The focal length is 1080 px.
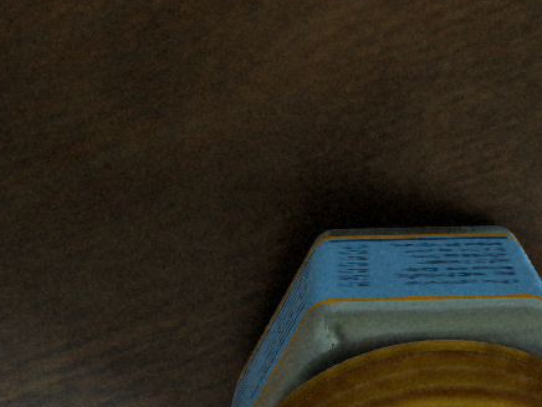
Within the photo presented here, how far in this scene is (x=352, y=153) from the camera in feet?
0.416

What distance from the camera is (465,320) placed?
0.318 ft

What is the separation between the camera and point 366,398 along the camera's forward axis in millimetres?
84

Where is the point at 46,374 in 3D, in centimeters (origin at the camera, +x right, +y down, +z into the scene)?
(-2.8, 2.1, 13.7)

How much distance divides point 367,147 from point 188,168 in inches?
0.84

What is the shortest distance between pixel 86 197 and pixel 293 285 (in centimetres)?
2.7

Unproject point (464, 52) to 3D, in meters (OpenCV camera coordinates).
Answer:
(0.022, -0.017, 0.123)

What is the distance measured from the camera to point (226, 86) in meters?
0.126

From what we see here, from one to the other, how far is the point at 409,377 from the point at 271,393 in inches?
0.79

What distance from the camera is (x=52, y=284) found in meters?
0.134

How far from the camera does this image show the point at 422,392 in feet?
0.267

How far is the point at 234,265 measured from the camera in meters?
0.131

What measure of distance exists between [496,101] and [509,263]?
0.022 meters

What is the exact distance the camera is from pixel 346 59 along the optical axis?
4.88 inches

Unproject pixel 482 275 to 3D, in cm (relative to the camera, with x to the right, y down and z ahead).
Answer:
(2.2, 0.7, 10.8)

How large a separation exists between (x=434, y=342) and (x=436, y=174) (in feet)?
0.133

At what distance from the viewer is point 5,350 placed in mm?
136
